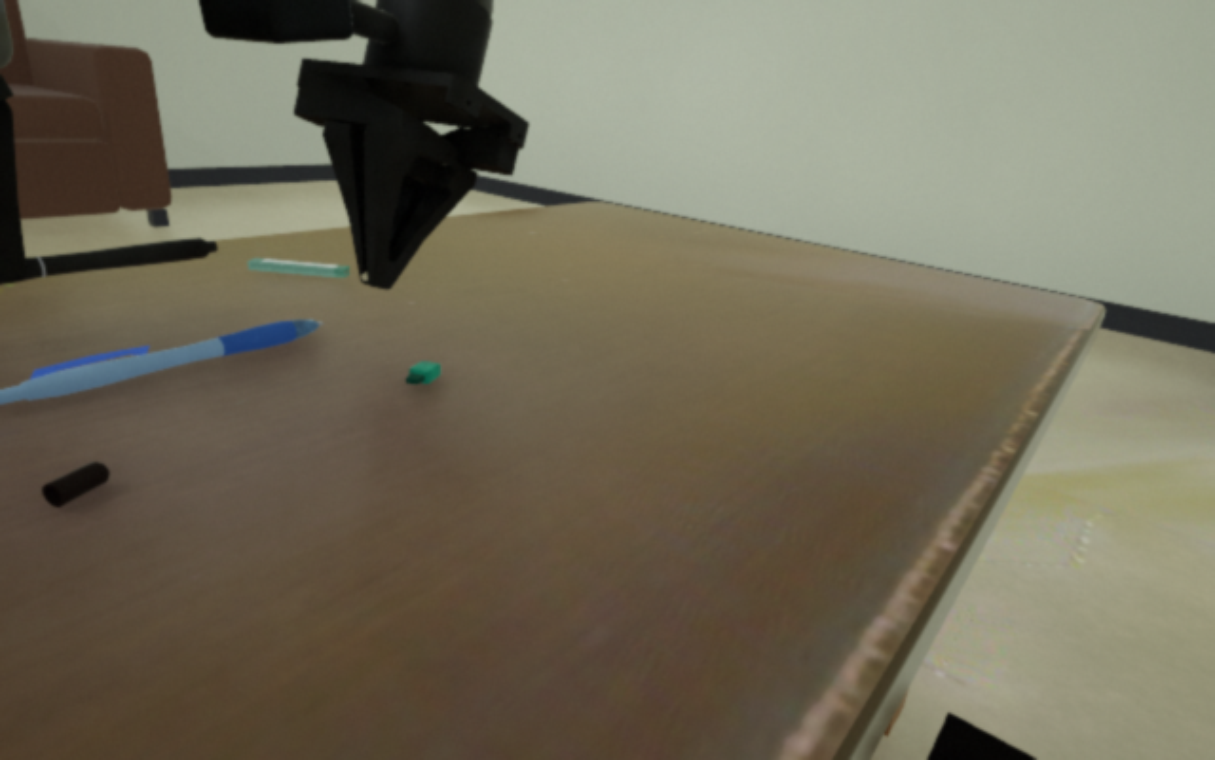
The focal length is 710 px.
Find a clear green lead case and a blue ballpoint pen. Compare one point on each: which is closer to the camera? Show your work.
Clear green lead case: at (299, 268), depth ≈ 48.4 cm
Blue ballpoint pen: at (259, 339), depth ≈ 35.0 cm
Compare the depths: 35.0 < 48.4
Closer: blue ballpoint pen
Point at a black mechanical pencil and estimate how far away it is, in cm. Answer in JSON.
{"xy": [194, 249], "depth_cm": 38.9}
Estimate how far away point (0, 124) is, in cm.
29.5
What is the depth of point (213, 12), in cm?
27.6
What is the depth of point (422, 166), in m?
0.36
